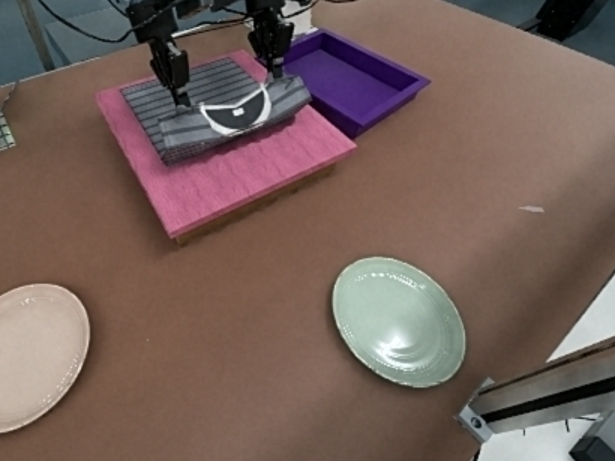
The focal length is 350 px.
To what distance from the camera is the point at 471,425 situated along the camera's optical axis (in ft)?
1.978

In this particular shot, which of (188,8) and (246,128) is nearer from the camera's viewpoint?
(188,8)

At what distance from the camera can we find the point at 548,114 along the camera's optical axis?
1092mm

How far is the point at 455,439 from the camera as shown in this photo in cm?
60.0

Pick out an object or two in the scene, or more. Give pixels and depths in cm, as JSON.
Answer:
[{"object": "pink board", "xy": [264, 162], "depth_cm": 68.1}, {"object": "green plate", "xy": [378, 326], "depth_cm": 65.1}]

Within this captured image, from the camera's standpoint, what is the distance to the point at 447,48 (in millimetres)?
1230

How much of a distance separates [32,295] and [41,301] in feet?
0.059

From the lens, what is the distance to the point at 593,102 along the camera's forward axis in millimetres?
1161

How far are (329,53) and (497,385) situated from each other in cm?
92.7

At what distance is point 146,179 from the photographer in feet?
1.963

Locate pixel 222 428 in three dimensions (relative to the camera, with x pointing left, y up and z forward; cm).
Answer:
(13.1, -25.8, 52.2)

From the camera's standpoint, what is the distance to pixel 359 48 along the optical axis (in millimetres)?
1030

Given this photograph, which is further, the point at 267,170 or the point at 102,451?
the point at 267,170

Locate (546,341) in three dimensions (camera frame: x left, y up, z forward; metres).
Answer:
(-0.343, -0.152, 0.715)

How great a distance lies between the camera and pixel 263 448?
0.526 m

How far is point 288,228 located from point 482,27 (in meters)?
1.167

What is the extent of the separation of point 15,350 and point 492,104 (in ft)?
4.019

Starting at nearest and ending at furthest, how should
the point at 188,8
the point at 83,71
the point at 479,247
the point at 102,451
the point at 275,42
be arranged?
the point at 102,451 → the point at 188,8 → the point at 275,42 → the point at 479,247 → the point at 83,71
